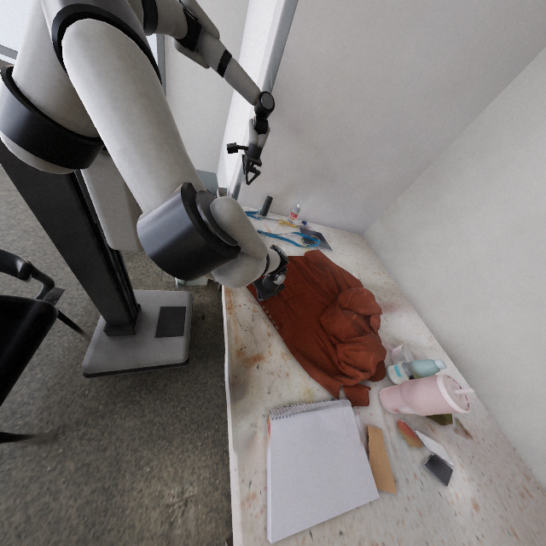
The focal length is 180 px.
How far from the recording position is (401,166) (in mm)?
1089

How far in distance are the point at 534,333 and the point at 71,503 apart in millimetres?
2033

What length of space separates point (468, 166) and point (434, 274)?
0.595 metres

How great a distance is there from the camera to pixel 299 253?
3.303 feet

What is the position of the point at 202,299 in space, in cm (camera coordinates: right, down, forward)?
(-58.5, 22.3, 148.5)

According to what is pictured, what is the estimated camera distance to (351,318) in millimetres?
745

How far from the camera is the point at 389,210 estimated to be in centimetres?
133.4

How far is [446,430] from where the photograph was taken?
679 mm

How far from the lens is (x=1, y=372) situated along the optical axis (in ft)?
1.886

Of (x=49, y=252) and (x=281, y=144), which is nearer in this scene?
(x=281, y=144)

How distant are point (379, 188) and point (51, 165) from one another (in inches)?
56.50

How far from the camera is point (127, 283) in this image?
80.6cm

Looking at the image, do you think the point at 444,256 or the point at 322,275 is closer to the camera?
the point at 322,275

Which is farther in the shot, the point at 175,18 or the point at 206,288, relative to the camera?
the point at 206,288

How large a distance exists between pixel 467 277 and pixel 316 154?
3.330 ft

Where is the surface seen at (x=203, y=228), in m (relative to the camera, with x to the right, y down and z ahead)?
(-0.060, -0.039, 0.155)

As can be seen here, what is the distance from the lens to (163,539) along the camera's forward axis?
2.501ft
